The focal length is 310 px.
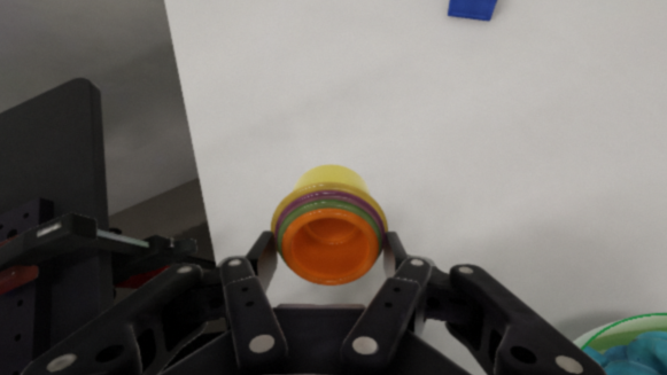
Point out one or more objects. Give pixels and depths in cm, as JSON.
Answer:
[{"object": "small yellow stacking cup", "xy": [315, 179], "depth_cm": 17.2}, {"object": "green stacking cup", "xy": [319, 203], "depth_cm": 15.0}, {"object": "purple stacking cup", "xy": [372, 213], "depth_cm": 15.6}, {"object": "orange stacking cup", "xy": [316, 235], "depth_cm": 19.1}]

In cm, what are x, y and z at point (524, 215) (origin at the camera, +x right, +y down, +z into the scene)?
(18.7, 2.7, 29.7)

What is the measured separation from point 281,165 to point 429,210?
0.180 m

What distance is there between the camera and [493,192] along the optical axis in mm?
311

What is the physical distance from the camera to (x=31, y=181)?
1.001 ft

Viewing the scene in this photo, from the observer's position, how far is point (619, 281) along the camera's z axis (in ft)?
0.856

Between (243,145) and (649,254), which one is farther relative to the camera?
(243,145)

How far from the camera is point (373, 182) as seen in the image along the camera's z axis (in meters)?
0.343

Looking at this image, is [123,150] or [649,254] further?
[123,150]

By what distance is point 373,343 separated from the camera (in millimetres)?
75

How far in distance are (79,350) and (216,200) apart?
0.309 m

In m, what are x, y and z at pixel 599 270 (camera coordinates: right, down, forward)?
(0.237, 0.074, 0.267)

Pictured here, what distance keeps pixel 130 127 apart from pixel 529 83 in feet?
3.049

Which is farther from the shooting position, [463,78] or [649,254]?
[463,78]

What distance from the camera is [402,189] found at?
333mm

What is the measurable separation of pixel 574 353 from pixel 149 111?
3.156 ft

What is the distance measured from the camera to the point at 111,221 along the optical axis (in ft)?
3.822

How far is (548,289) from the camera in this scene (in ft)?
0.887
